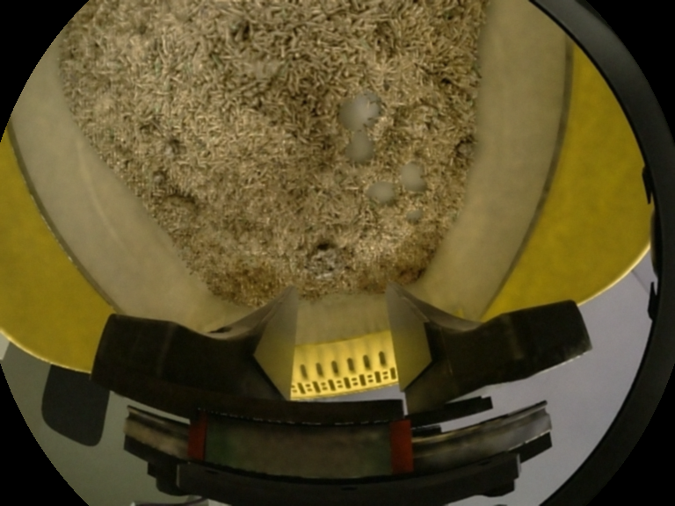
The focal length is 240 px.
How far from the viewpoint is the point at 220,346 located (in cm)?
5.3

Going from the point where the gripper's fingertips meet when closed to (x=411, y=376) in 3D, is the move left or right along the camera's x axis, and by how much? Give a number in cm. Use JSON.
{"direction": "right", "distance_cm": 3.0}

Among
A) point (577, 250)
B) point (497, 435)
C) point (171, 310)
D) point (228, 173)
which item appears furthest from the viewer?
point (171, 310)

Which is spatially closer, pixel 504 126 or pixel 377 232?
pixel 504 126

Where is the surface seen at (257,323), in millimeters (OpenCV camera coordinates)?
(-29, 26, 84)

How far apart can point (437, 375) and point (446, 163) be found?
0.459ft

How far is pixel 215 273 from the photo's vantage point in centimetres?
20.8

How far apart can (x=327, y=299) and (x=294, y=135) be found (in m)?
0.17

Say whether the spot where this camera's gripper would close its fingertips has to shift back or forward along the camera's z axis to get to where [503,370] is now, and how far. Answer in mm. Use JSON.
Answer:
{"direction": "back", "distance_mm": 107}

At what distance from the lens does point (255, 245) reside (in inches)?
7.56

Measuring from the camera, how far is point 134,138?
0.10 m

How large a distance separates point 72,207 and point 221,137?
0.10 metres

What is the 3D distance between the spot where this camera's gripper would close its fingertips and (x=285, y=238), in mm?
64

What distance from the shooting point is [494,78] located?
0.09 metres

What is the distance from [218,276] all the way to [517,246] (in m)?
0.24

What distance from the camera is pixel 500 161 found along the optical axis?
117mm

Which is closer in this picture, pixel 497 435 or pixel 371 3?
pixel 497 435

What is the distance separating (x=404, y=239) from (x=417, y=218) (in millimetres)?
22

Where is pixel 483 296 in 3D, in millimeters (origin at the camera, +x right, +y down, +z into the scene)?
(114, 34, 165)

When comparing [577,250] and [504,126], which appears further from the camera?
[504,126]

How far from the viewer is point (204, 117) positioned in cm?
11.1

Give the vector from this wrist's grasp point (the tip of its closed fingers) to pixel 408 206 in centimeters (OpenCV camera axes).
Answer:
(5.0, -5.1, 3.0)

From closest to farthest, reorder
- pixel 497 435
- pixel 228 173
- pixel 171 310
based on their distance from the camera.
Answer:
pixel 497 435 < pixel 228 173 < pixel 171 310

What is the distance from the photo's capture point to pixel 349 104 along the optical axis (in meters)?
0.13

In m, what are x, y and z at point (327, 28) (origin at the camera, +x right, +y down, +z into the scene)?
(-0.005, -0.119, 0.091)

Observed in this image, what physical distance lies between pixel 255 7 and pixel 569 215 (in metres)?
0.17

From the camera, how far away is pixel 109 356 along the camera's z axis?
30 mm
